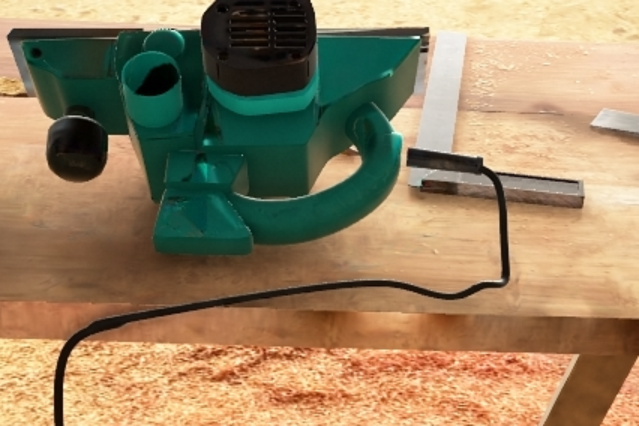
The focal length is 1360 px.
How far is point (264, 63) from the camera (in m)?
0.904
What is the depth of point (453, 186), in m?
1.056
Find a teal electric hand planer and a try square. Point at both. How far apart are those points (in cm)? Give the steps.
Teal electric hand planer: at (272, 87), depth ≈ 92.5 cm
Try square: at (441, 138), depth ≈ 112.5 cm
Gap in the image plane ≈ 12.9 cm
Depth gap = 112.5 - 92.5 = 20.0 cm
Total distance = √(gap in the image plane² + depth gap²) = √(12.9² + 20.0²) = 23.8 cm
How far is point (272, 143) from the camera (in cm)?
94.4
